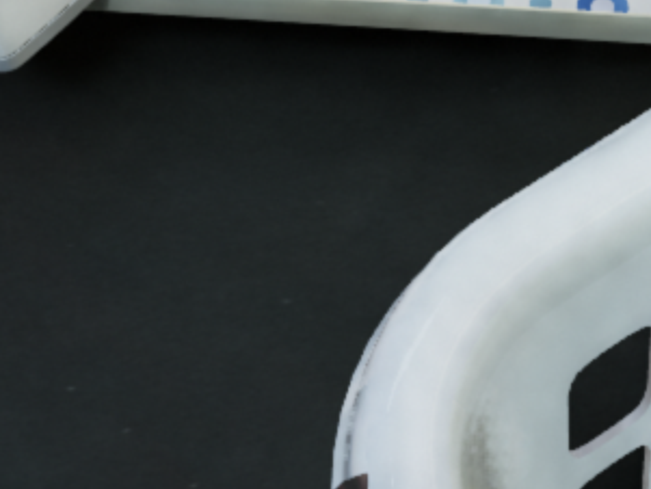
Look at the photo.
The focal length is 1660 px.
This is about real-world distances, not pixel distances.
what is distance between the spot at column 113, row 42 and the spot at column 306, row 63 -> 0.042 m
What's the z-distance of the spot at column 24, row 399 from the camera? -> 0.324 m
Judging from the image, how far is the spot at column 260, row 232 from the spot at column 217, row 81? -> 0.038 m
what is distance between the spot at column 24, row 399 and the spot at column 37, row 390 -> 0.003 m
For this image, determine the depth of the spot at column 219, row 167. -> 0.345 m
